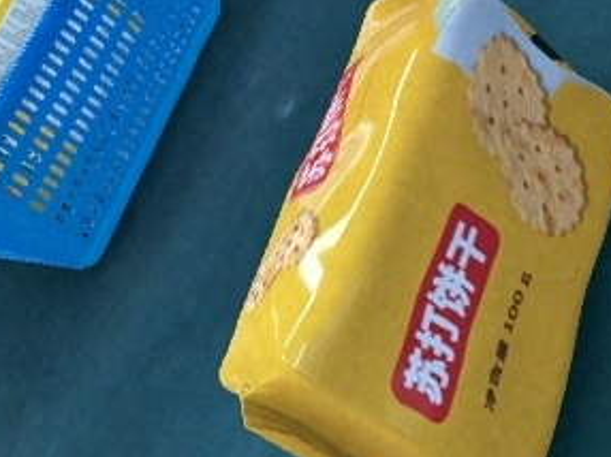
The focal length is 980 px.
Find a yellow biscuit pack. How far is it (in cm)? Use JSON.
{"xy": [366, 317], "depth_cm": 24.3}
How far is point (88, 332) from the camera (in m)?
0.536
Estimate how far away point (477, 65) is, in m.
0.269
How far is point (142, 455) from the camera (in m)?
0.434
